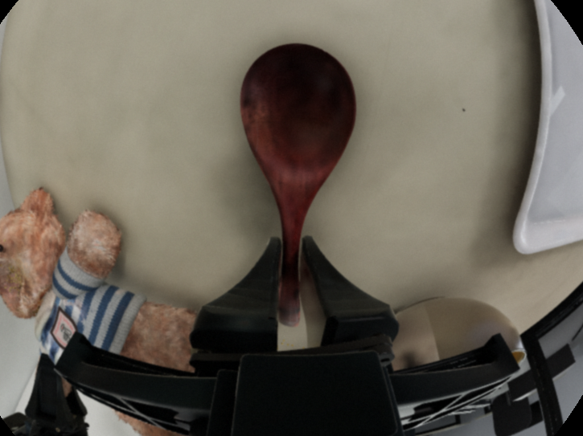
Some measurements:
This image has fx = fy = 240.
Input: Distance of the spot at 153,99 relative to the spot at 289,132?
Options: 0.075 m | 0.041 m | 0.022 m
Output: 0.075 m
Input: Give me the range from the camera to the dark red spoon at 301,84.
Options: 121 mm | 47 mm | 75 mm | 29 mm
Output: 75 mm
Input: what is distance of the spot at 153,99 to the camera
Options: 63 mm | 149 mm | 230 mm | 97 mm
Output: 97 mm
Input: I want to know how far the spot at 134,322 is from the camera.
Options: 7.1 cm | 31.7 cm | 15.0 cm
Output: 15.0 cm
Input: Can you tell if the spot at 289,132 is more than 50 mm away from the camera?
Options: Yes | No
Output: Yes
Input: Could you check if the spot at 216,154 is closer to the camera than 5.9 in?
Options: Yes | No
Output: Yes
